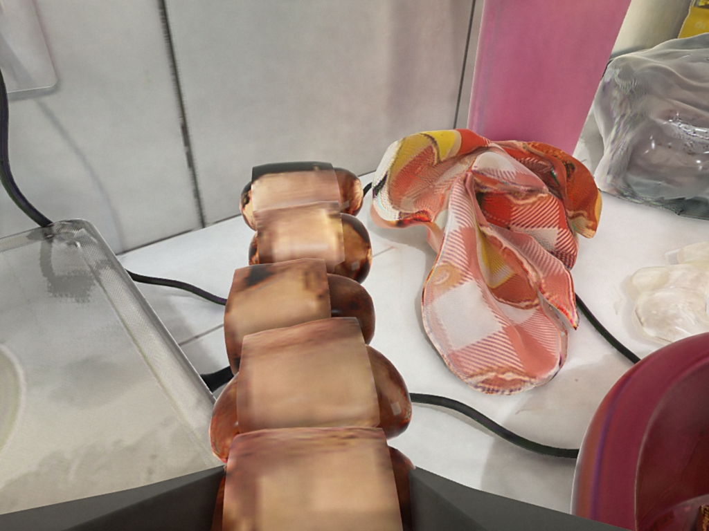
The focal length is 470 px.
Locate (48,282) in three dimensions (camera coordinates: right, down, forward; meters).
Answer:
(-0.145, 0.008, 0.224)

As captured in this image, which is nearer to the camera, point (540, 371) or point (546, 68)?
point (540, 371)

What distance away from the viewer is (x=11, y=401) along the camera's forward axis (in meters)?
0.17

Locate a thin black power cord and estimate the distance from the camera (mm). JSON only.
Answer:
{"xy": [449, 402], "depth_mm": 266}

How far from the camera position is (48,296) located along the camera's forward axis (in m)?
0.21

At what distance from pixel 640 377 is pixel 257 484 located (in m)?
0.17

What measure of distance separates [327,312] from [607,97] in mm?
619

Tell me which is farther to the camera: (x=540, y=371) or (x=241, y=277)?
(x=540, y=371)

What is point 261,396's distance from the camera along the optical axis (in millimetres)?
100

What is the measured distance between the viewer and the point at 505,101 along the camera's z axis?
0.45 meters

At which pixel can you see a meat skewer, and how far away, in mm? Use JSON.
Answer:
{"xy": [306, 301], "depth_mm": 125}

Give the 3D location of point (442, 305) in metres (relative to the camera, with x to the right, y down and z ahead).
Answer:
(0.062, 0.028, 0.335)

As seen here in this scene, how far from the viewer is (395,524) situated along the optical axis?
79 millimetres

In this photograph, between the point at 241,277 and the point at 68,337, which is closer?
the point at 241,277

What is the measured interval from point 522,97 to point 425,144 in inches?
5.42

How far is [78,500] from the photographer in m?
0.06

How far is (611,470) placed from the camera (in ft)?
0.52

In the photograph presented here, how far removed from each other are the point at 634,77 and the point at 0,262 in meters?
0.62

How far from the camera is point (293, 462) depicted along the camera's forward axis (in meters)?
0.09
